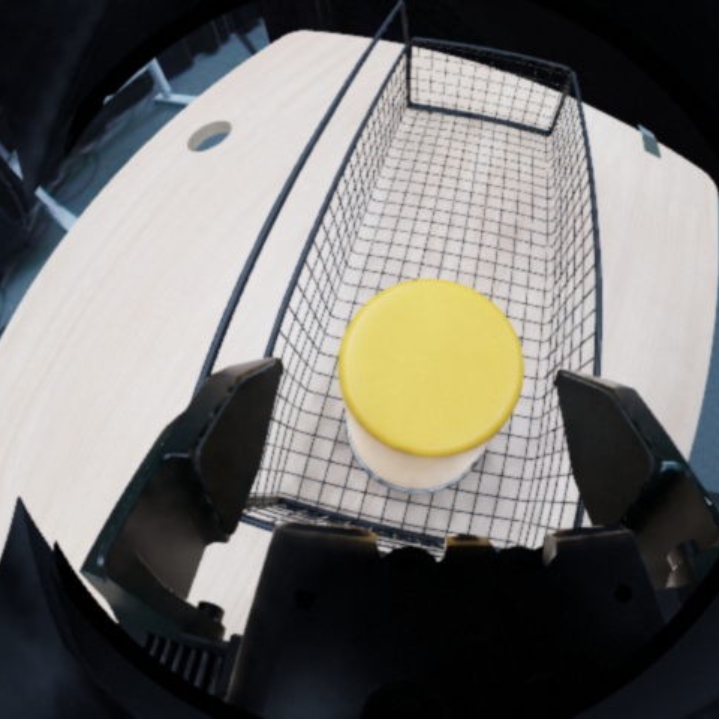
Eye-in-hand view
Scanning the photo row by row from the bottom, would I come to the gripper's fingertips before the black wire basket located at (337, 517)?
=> No.
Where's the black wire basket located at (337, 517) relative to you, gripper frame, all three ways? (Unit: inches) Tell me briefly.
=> Go 1.7 inches left, 4.9 inches down and 1.5 inches forward.
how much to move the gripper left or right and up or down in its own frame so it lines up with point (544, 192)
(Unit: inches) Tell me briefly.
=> Shift 4.2 inches right and 1.4 inches up.
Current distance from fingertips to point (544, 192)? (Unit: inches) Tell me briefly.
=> About 10.0 inches from point (544, 192).
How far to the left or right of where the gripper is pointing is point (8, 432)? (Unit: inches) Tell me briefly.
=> Best guess: 14.6 inches left.
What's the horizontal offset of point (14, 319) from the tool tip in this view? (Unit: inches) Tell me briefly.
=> 16.3 inches left, roughly.
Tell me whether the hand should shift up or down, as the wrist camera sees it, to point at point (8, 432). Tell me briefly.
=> Looks like down.
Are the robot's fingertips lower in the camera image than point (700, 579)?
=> No.
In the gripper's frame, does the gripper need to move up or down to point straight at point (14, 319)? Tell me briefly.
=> It's down.
